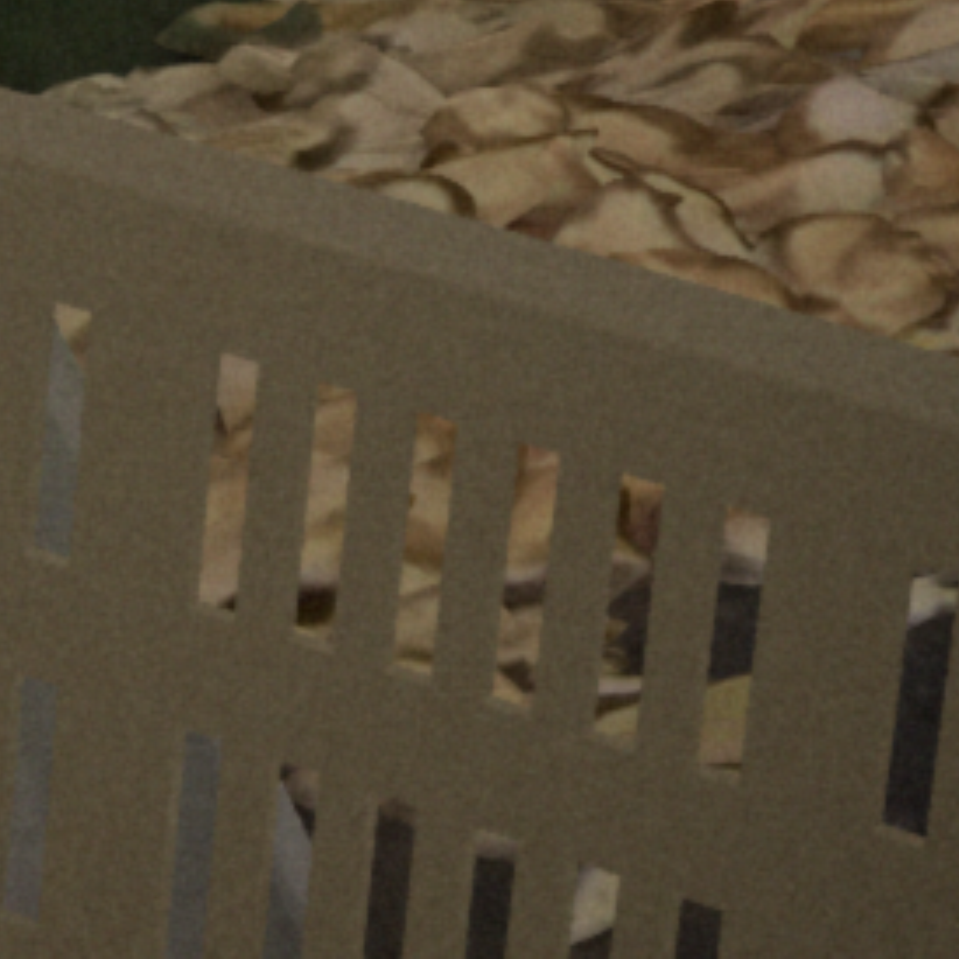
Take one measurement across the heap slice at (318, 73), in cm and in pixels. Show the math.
Real size ≈ 1.6 cm
Edge pixels: (287, 86), (377, 49)
Size in pixels = √((377 - 287)² + (86 - 49)²) = 97 px
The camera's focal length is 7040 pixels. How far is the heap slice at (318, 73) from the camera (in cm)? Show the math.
Distance from the camera = focal length · real size / size in pixels = 7040 · 1.6 / 97 = 116.1 cm
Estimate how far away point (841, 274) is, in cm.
107.9
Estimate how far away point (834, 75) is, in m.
1.154
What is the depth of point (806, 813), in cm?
68.5
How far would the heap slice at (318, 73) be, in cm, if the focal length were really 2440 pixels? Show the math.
Distance from the camera = focal length · real size / size in pixels = 2440 · 1.6 / 97 = 40.2 cm
